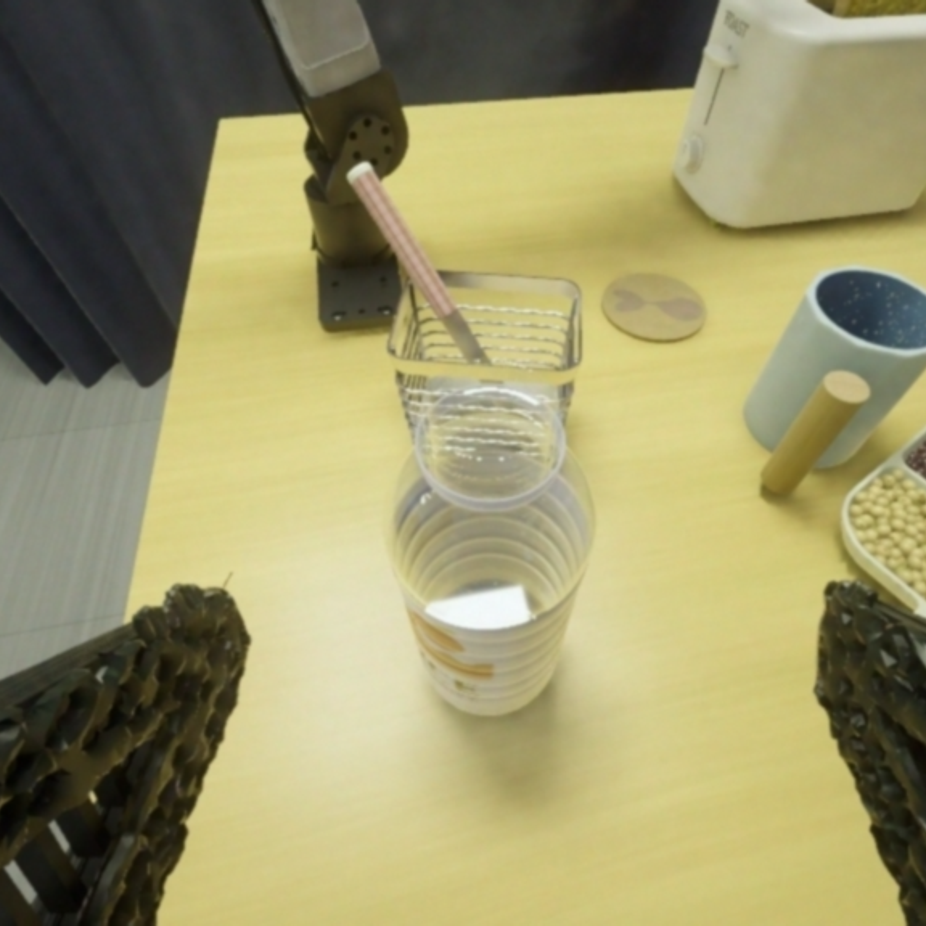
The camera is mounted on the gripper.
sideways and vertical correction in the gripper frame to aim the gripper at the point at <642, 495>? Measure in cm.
right 9 centimeters, down 13 centimeters
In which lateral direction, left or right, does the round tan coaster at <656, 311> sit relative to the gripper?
right
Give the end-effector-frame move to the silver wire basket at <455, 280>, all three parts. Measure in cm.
left 3 centimeters, up 1 centimeter and forward 29 centimeters
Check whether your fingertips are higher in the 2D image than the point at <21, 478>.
no
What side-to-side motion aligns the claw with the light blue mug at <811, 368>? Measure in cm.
right 18 centimeters
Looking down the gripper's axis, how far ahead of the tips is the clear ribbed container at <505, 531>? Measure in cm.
7 centimeters
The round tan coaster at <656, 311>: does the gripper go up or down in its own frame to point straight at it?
down
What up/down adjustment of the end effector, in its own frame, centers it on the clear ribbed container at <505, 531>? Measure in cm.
down 3 centimeters
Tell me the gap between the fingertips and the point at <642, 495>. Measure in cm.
30 centimeters
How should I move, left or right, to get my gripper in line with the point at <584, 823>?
right
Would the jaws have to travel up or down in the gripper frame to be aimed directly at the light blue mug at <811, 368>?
down
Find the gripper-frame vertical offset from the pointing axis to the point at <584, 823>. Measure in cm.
down 21 centimeters
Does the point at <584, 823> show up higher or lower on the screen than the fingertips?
lower
